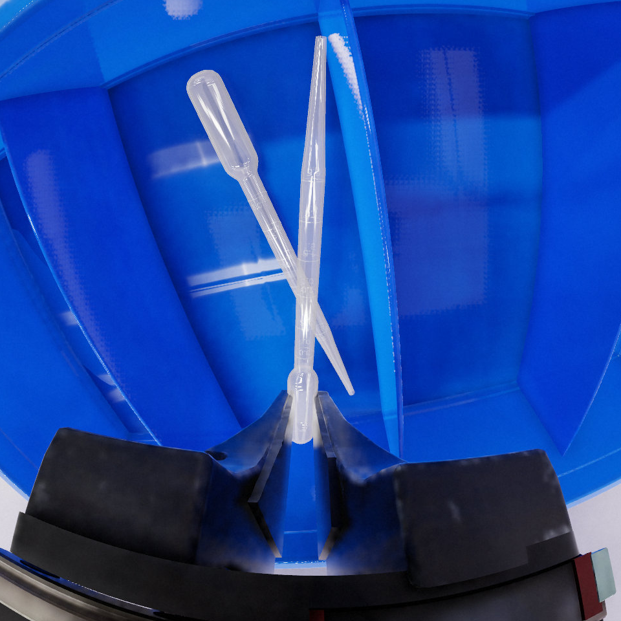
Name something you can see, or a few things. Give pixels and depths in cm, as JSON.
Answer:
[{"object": "clear plastic dropper", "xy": [315, 141], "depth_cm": 8.9}]

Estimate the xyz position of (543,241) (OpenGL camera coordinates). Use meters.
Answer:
(0.101, 0.030, -0.124)

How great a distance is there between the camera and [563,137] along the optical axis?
0.294 feet

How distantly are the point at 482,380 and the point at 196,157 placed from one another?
0.574ft

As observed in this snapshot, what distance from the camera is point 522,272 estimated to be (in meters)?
0.135

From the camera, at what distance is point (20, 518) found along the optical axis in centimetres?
2.1

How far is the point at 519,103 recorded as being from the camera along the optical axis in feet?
0.318

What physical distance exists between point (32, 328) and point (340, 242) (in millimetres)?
158

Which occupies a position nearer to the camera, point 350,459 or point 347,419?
point 350,459

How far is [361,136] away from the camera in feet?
0.214

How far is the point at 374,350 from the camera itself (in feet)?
0.518

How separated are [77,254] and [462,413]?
0.604ft

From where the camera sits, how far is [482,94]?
97 mm

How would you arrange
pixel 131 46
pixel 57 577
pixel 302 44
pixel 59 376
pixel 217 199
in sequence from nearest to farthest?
1. pixel 57 577
2. pixel 131 46
3. pixel 302 44
4. pixel 217 199
5. pixel 59 376

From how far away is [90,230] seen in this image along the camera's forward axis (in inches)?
3.48

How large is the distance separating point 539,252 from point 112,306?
170 mm

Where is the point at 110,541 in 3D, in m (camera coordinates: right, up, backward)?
(-0.019, -0.022, -0.024)

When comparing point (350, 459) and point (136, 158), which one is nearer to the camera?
point (350, 459)
